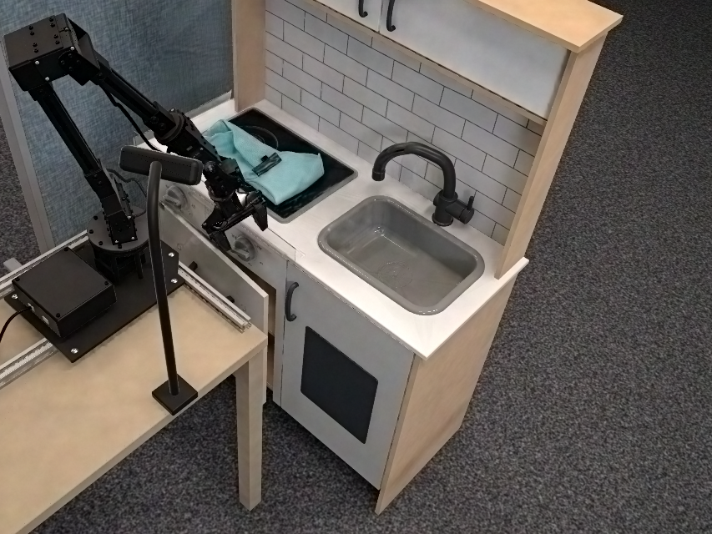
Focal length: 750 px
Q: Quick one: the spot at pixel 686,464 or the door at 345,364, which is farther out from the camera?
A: the spot at pixel 686,464
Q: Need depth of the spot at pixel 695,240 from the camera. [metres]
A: 2.13 m
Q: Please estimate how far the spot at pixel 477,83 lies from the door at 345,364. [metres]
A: 0.50 m
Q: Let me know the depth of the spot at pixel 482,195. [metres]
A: 1.23 m
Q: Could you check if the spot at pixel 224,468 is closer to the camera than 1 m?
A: no
